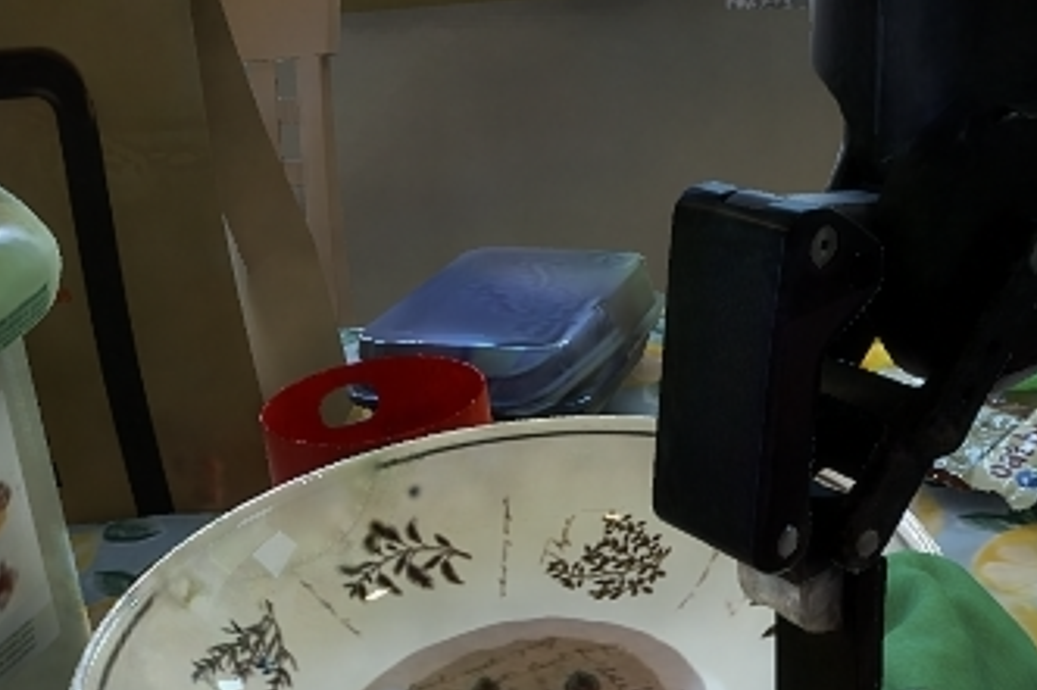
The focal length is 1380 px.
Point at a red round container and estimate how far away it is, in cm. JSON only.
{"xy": [404, 413], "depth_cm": 78.8}
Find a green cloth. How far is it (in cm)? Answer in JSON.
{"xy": [947, 641], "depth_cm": 46.2}
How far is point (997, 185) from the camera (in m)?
0.23
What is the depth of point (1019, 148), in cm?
23.3
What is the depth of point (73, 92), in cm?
68.9
